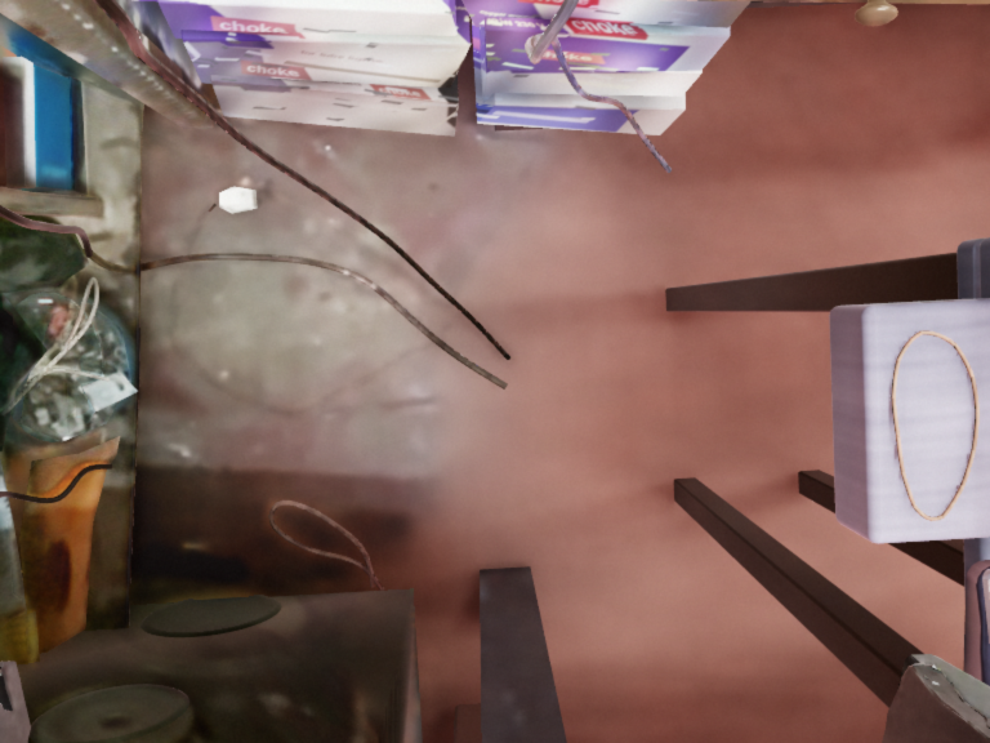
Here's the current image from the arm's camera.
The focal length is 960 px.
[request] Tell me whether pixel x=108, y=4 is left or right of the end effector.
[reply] left
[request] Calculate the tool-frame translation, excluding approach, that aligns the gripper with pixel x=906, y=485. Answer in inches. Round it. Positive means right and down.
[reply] +6, +5
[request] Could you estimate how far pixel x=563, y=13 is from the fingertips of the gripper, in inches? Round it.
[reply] 11
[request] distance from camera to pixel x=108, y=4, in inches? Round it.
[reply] 12
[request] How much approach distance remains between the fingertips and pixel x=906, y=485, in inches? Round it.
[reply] 9
